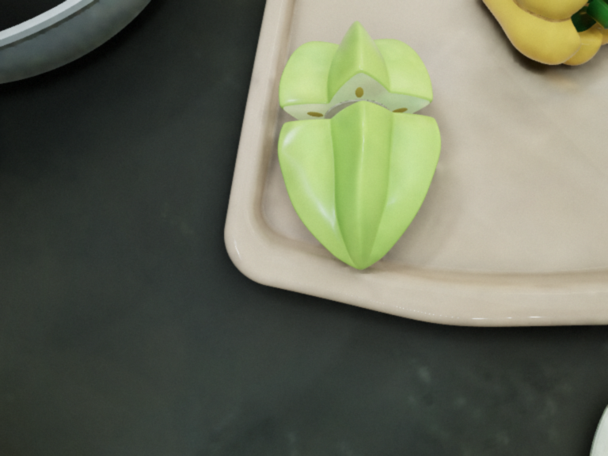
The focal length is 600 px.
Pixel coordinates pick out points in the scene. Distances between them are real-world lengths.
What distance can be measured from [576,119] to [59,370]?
19.9 cm

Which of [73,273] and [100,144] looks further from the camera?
[100,144]

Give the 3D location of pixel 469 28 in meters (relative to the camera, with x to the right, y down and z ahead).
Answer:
(0.064, -0.078, 0.233)

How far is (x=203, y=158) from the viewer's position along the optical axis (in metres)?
0.226

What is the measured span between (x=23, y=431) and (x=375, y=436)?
113 millimetres

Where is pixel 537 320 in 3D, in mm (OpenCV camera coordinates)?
(70, 28, 180)

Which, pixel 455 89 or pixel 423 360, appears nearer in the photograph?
pixel 423 360

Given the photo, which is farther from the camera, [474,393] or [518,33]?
[518,33]

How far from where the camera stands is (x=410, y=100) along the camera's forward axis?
7.48 inches

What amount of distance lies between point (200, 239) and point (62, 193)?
5.8 cm

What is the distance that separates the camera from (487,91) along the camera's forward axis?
8.72 inches

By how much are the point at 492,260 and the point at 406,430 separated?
0.062 metres

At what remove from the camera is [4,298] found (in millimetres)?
211

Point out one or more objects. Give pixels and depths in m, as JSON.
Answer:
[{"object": "toy star fruit", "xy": [328, 175], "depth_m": 0.186}]

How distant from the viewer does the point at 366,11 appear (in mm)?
242

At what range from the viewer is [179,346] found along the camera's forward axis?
199 millimetres

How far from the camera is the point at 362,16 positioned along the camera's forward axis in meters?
0.241

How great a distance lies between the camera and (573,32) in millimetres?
200
